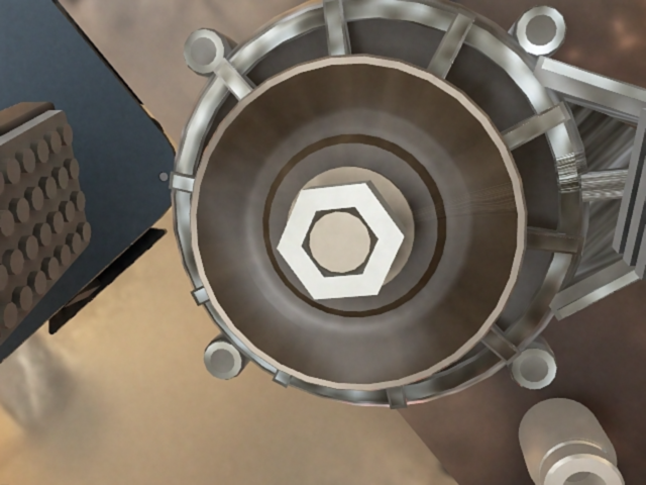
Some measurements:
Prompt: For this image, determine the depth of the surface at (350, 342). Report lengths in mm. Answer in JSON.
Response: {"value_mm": 144}

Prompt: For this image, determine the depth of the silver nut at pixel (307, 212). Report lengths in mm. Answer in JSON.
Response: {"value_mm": 119}

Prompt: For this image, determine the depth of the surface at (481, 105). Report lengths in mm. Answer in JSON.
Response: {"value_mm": 168}

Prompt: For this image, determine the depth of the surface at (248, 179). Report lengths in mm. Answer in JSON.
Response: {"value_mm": 142}

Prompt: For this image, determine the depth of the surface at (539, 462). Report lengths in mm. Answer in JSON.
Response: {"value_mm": 209}

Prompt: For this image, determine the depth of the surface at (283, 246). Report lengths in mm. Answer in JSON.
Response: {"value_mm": 121}

